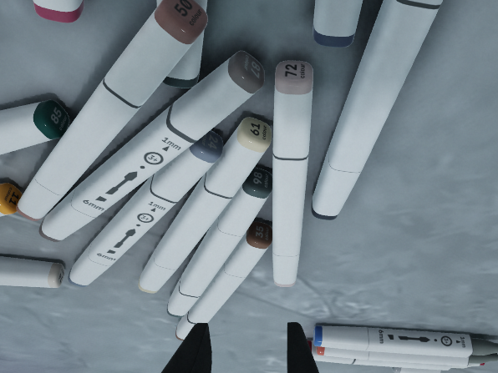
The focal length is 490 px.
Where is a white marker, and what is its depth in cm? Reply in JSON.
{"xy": [363, 119], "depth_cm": 17.5}
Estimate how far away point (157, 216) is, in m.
0.227
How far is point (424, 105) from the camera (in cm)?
18.9
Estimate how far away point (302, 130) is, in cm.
18.1
